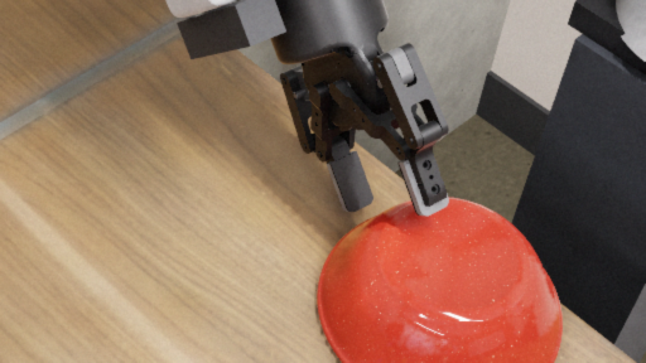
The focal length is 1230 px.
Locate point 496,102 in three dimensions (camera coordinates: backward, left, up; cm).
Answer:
(-211.5, -29.8, 13.6)

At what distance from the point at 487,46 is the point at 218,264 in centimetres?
128.9

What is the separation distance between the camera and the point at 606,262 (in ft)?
3.657

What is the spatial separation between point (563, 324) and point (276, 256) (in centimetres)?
19.5

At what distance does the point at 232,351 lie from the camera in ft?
2.527

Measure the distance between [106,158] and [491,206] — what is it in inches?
49.05

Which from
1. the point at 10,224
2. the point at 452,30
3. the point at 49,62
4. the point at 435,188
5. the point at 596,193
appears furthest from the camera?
the point at 452,30

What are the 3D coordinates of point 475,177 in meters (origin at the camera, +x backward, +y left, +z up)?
(-2.070, -0.256, 0.007)

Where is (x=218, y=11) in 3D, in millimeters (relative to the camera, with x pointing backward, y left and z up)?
(-720, 61, 99)

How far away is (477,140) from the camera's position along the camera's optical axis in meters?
2.127

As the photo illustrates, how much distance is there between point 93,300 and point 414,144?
0.756 ft

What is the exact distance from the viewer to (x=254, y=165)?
2.865 ft

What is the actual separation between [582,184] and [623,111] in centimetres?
10.1

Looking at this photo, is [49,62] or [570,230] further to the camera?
[570,230]

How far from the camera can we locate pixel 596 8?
99.1cm

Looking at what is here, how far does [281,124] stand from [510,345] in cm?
25.5

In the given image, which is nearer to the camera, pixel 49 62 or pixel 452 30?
pixel 49 62

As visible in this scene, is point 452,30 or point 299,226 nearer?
point 299,226

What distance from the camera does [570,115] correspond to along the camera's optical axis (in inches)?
41.35

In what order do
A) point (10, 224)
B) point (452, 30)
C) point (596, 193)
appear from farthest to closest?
point (452, 30)
point (596, 193)
point (10, 224)

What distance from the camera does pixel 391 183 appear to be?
0.876 meters

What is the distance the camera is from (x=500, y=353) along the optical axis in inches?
29.36

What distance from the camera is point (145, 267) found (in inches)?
31.71
